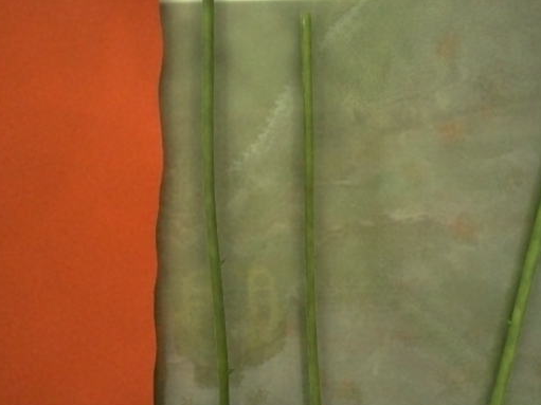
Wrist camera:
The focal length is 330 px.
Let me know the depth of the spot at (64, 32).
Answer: about 13.4 centimeters
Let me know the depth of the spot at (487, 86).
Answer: about 16.6 centimeters
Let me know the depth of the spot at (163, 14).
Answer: about 14.3 centimeters
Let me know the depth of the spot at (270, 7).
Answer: about 14.9 centimeters
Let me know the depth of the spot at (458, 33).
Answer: about 16.0 centimeters
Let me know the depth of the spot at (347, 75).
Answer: about 15.7 centimeters
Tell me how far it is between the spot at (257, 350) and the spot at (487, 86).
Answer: about 17.1 centimeters
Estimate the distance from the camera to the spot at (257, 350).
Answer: about 17.3 centimeters
